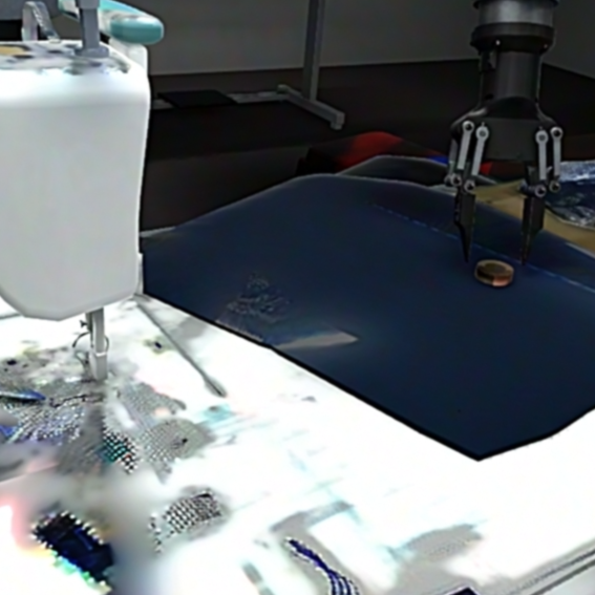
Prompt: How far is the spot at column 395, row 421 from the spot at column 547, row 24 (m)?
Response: About 0.369 metres

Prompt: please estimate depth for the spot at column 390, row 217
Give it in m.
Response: About 0.829 metres

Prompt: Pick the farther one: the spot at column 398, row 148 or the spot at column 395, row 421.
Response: The spot at column 398, row 148

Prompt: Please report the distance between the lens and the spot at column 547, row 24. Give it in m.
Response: About 0.681 metres

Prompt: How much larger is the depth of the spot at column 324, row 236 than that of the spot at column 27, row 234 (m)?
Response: About 0.331 metres

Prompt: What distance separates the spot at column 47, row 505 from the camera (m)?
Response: About 0.445 metres

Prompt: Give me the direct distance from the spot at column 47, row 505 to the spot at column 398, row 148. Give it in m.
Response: About 1.801 metres

